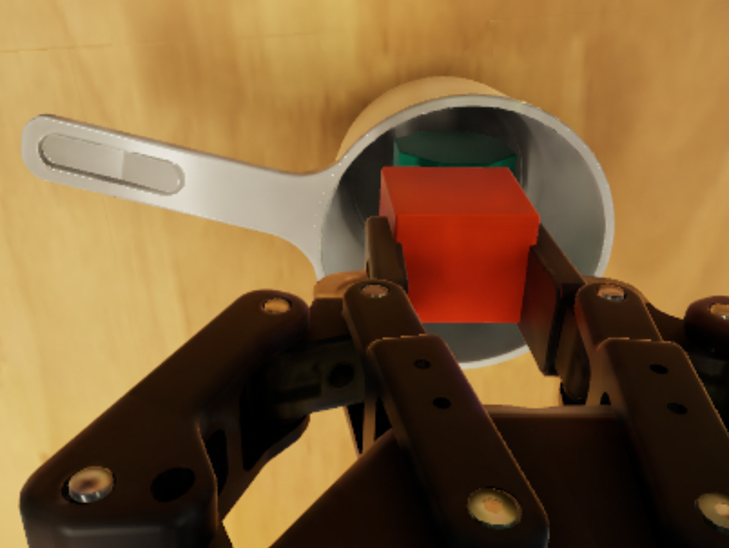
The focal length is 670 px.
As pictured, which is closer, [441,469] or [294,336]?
[441,469]

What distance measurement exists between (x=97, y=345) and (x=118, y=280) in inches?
1.32

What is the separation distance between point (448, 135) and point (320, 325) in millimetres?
126

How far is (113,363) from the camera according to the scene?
0.926 ft

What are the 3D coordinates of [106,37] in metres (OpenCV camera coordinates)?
(-0.087, -0.080, 0.222)

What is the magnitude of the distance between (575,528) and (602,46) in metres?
0.19

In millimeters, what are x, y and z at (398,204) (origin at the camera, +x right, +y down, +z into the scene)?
(8, -16, 154)

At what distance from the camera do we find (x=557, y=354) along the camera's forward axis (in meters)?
0.14

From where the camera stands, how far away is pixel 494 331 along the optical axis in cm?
22.4

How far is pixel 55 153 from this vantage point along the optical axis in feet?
0.61

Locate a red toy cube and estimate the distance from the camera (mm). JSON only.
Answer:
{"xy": [466, 253], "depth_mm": 154}

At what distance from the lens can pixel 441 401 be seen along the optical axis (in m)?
0.09

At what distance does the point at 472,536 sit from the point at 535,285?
3.34 inches

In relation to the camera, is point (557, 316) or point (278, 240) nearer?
point (557, 316)

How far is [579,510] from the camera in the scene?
0.277 ft

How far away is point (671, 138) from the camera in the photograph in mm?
244

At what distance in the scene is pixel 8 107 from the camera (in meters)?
0.23
